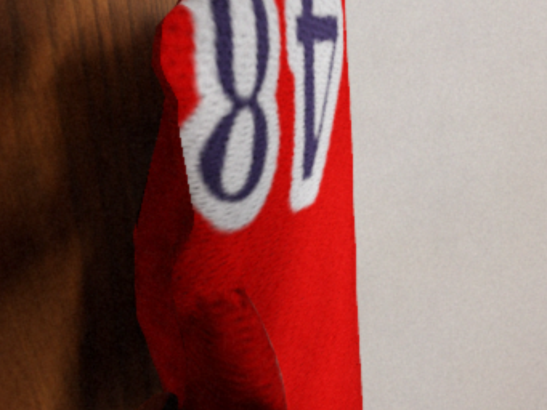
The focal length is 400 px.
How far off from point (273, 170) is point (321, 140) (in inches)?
0.66

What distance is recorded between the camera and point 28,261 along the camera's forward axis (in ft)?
0.42

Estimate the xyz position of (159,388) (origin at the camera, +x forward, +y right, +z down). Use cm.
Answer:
(21.5, -6.0, 9.2)

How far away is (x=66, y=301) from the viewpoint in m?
0.15

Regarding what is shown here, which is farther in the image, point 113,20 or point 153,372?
point 153,372

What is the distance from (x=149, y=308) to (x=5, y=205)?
56 millimetres

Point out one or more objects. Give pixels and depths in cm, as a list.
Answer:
- red shirt (206, 221): 6.6 cm

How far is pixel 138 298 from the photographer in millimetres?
135

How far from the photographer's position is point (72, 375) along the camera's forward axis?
15.6cm

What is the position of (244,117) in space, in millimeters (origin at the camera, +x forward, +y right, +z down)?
(63, -5, -14)

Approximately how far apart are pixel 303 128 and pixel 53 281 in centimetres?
11.4

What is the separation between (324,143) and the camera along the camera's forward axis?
3.24 inches

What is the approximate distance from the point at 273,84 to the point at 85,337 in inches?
5.46

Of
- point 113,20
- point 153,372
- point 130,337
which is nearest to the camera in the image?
point 113,20

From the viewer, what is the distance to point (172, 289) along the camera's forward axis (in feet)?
0.22

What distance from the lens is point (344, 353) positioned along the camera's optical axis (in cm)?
9.3

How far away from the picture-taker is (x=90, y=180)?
0.499 ft
